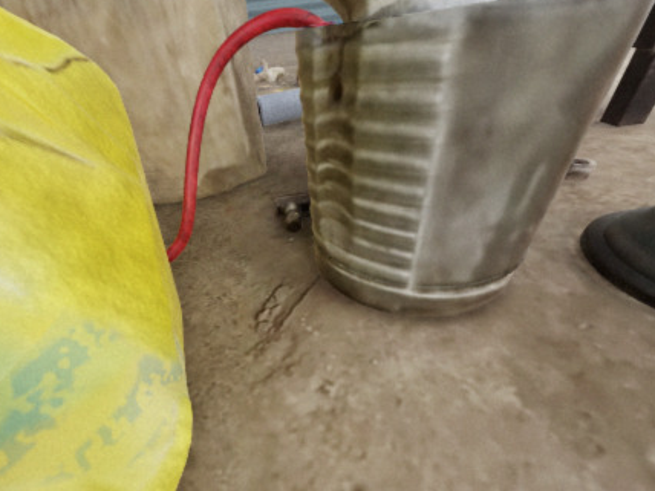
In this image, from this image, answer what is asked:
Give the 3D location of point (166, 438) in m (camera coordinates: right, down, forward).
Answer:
(-0.071, 0.085, 0.106)

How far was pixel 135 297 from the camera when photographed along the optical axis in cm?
12.3

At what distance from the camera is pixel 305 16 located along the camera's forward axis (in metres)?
0.254

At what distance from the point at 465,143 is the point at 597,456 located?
17.1 cm

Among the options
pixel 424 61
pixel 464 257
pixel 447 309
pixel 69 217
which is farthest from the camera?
pixel 447 309

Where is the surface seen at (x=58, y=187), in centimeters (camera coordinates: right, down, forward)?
(-10.8, -2.3, 10.1)

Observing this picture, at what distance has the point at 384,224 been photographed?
204 mm

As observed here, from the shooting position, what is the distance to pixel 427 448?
0.158 meters

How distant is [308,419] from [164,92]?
34.1 centimetres

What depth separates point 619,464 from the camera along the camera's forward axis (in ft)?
0.537

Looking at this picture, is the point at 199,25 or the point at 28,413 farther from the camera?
the point at 199,25

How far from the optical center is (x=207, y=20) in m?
0.292

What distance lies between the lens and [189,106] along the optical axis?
1.054 ft

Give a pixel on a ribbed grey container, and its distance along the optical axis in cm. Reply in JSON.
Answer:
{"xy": [409, 112], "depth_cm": 17.3}

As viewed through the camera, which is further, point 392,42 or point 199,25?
point 199,25

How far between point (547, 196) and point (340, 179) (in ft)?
0.386

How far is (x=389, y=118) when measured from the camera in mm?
180

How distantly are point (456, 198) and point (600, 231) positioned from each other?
0.641ft
